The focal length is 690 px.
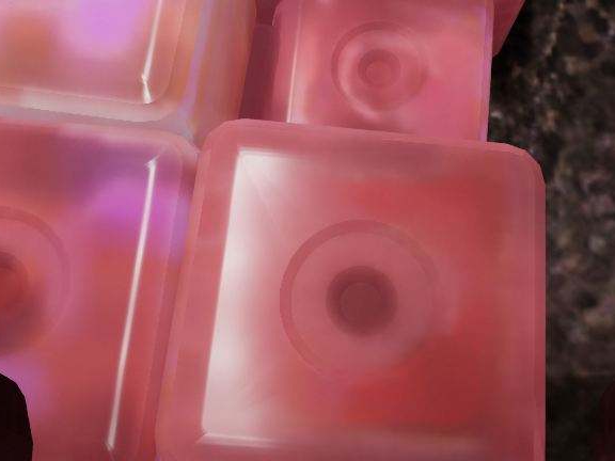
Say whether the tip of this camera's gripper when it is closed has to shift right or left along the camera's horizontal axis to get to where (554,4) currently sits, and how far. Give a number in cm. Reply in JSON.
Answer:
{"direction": "right", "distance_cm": 8.5}

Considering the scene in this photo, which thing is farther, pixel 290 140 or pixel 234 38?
pixel 234 38

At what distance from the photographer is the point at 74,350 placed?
0.10 meters

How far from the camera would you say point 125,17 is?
11.5cm

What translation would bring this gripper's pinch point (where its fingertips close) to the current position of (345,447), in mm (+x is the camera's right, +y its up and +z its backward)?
(6, -16, -22)

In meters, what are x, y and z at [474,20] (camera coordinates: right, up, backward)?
(0.042, 0.053, -0.172)

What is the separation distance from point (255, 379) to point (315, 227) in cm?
2.4

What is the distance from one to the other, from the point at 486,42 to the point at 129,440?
127mm

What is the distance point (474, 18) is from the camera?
0.565 ft

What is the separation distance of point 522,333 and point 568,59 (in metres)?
0.16

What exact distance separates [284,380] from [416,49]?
103 mm

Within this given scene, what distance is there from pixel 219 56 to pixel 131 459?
0.07 m

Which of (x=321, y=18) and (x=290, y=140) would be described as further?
(x=321, y=18)

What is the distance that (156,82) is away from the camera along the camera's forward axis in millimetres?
113

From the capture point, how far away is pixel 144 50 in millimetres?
114

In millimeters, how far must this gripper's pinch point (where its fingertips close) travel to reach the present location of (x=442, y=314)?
34

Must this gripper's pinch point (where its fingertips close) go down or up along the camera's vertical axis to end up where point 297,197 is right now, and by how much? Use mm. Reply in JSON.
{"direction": "up", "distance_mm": 20}

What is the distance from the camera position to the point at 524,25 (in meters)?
0.23

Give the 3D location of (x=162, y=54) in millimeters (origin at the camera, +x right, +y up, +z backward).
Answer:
(-24, 29, -114)

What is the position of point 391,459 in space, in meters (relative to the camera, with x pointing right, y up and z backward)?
(0.012, -0.032, -0.097)

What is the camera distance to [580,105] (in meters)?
0.22

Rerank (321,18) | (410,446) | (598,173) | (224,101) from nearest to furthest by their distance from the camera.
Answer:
(410,446) < (224,101) < (321,18) < (598,173)

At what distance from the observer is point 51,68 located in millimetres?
113

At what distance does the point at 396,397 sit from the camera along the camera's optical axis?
3.89 inches

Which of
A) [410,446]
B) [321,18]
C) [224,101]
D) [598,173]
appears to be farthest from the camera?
[598,173]

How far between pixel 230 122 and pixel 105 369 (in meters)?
0.04

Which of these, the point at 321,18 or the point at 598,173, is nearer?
the point at 321,18
